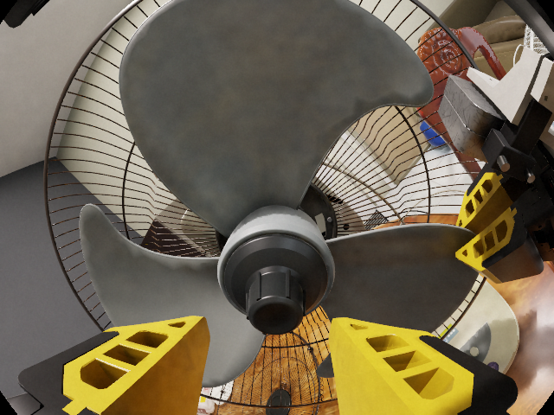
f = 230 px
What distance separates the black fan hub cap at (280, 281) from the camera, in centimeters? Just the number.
10.0

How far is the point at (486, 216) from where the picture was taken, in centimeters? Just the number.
11.0

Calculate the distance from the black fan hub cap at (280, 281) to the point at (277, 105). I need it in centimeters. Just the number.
9.8

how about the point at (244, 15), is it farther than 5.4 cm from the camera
Yes.

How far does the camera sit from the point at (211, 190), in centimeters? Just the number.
13.1

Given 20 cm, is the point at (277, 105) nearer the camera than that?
Yes.

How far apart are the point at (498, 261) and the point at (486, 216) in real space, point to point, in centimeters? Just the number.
4.3

